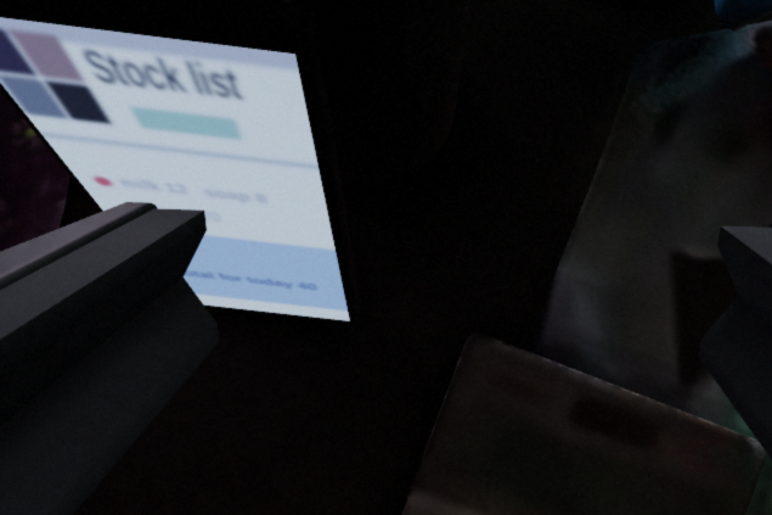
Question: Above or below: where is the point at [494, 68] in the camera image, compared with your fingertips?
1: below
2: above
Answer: 2

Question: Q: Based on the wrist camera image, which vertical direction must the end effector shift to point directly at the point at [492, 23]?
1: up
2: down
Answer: 1

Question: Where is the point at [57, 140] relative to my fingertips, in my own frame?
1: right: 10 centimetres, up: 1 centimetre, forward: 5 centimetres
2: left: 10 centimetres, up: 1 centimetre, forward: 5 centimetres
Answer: 2

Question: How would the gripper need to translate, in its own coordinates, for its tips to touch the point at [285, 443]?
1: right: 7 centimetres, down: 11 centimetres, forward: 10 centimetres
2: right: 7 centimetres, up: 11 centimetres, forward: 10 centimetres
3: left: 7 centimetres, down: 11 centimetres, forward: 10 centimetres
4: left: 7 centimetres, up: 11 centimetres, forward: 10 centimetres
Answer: 3

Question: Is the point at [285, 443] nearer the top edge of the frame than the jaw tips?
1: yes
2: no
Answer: 2

